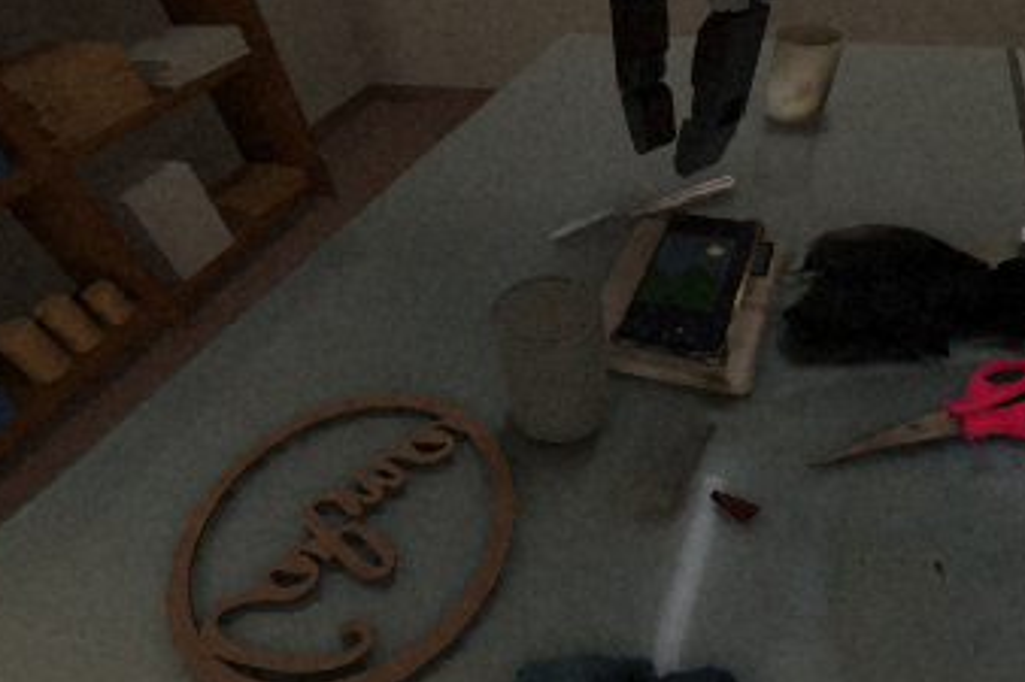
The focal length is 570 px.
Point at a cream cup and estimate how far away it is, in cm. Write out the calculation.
Pixel: (808, 83)
Opposite edges: (799, 123), (812, 24)
Size in the image = √((812 - 799)² + (123 - 24)²) = 100 px
Physical size ≈ 10.3 cm
Distance from the camera = focal length × physical size / size in the image = 570 × 10.3 / 100 = 58.7 cm
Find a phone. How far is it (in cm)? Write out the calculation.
Pixel: (689, 262)
Opposite edges: (642, 269), (742, 298)
Size in the image = √((742 - 642)² + (298 - 269)²) = 104 px
Physical size ≈ 7.7 cm
Distance from the camera = focal length × physical size / size in the image = 570 × 7.7 / 104 = 42.2 cm
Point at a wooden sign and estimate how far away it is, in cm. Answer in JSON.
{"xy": [204, 659], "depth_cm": 29.0}
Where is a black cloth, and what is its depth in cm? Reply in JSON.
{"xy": [856, 298], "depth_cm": 38.9}
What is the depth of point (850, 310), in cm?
38.3
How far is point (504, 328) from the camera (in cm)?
32.0
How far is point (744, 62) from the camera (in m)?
0.394
